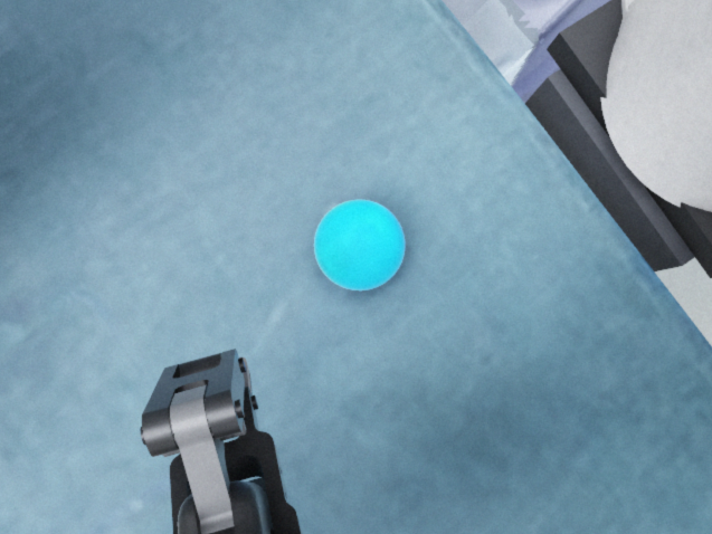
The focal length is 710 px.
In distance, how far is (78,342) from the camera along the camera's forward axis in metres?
0.409

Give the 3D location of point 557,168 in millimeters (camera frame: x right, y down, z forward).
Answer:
(122, -60, 435)

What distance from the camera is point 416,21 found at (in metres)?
0.440

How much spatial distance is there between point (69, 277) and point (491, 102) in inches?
10.77

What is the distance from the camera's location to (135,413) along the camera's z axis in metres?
0.406

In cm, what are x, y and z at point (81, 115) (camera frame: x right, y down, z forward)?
(-16.6, -9.1, 42.3)

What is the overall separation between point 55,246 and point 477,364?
0.257 metres

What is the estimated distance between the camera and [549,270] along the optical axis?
42.8 cm

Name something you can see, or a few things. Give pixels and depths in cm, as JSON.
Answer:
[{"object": "blue ball", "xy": [342, 240], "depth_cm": 37.4}]

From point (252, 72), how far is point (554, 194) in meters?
0.198

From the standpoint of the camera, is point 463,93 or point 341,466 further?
point 463,93

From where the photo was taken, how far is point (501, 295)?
16.73 inches

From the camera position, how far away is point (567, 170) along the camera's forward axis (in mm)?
435

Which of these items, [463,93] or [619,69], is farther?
[463,93]

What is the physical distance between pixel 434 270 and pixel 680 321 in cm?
14.8

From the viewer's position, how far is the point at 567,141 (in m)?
0.470

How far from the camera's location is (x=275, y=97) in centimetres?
43.0
